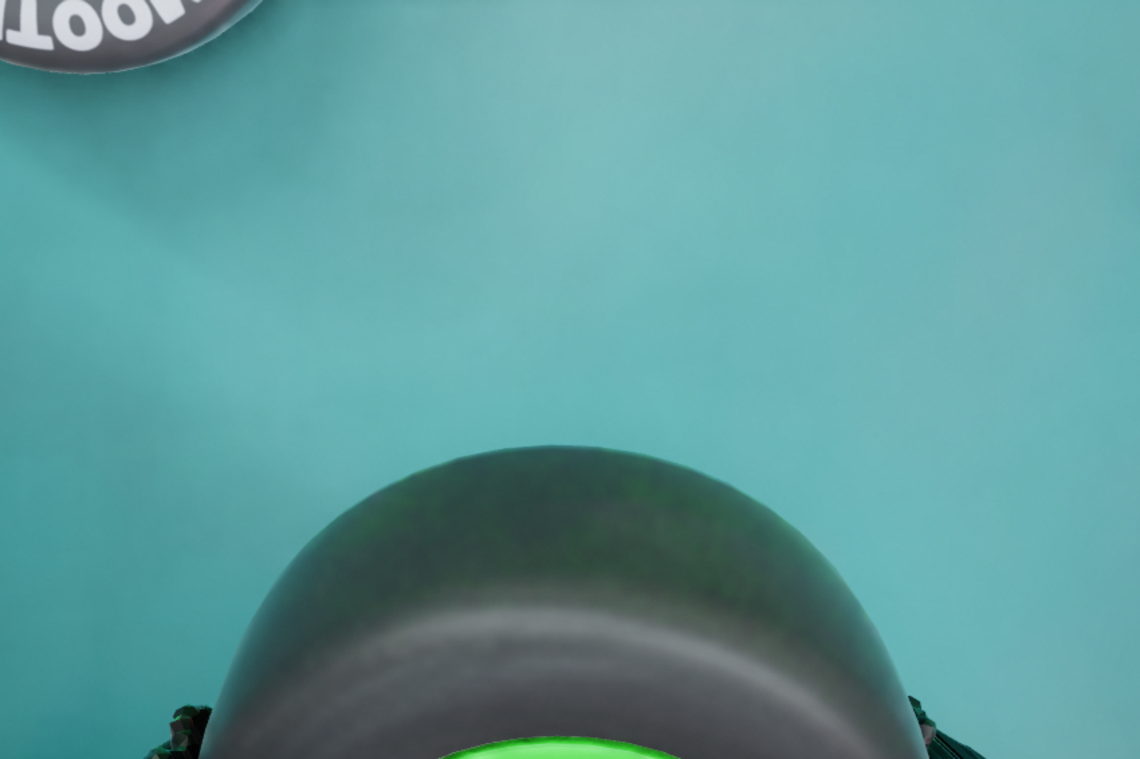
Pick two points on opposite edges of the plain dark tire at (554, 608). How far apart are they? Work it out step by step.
True span ≈ 4.0 cm
Edge pixels: (256, 608), (864, 608)
Apparent span = 864 - 256 = 608 px
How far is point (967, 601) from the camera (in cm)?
17.2
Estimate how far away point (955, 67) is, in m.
0.141
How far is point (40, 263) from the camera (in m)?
0.155
